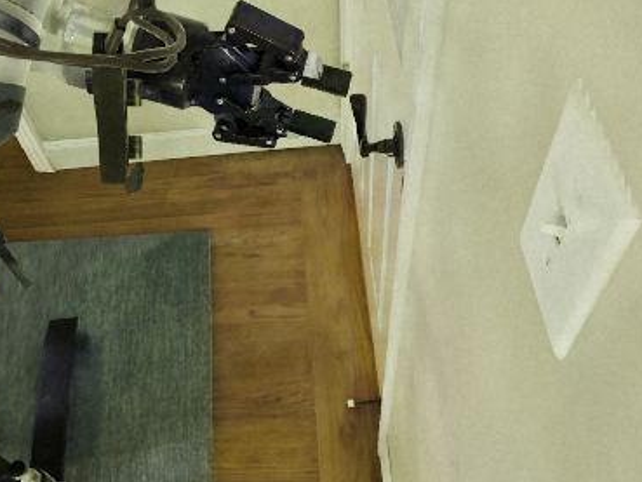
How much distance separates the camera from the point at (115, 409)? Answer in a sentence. The point at (115, 409) lies at roughly 169 cm from the camera.
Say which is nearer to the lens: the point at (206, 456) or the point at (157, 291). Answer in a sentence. Checking the point at (206, 456) against the point at (157, 291), the one with less depth is the point at (206, 456).
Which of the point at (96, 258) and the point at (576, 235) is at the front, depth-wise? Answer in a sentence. Looking at the point at (96, 258) and the point at (576, 235), the camera sits closer to the point at (576, 235).
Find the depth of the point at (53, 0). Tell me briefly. The camera depth at the point at (53, 0) is 51 cm.
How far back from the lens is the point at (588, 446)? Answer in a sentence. The z-distance from the camera to the point at (588, 446) is 36 cm.
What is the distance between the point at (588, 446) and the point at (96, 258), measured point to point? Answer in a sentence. Between the point at (588, 446) and the point at (96, 258), the distance is 177 cm.
